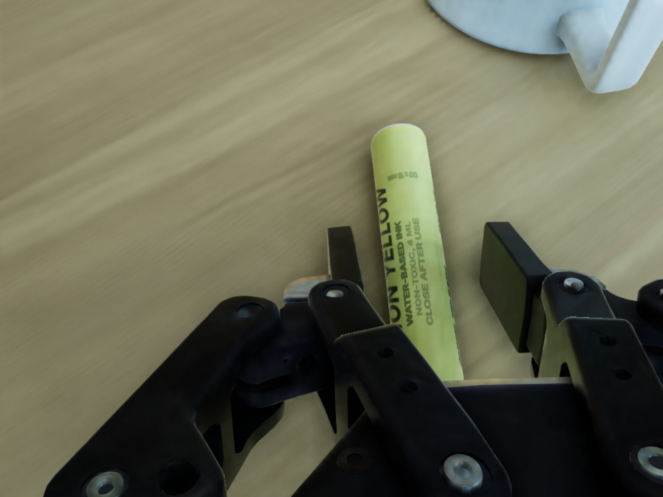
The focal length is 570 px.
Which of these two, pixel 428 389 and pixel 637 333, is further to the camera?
pixel 637 333

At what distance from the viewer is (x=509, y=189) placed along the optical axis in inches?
7.55

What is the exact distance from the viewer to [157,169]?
194 millimetres

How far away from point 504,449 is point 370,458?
0.020 meters

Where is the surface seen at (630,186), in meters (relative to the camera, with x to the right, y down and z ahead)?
(0.102, -0.021, 0.193)

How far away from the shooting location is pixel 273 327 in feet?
0.378

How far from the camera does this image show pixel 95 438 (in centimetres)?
8.4

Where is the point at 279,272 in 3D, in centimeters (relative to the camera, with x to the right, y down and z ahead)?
(-1.6, 0.8, 17.7)

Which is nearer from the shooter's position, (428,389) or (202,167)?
(428,389)

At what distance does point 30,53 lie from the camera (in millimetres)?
218

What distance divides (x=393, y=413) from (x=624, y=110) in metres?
0.178

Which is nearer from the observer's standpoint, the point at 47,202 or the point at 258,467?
the point at 258,467

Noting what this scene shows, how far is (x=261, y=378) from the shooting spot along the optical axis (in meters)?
0.118

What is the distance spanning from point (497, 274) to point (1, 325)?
0.145 meters

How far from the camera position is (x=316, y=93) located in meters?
0.211

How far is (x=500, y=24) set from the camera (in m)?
0.213

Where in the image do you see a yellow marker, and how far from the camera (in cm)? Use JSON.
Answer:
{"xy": [395, 158], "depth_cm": 17.5}

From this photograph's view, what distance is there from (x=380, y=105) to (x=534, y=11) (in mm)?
65
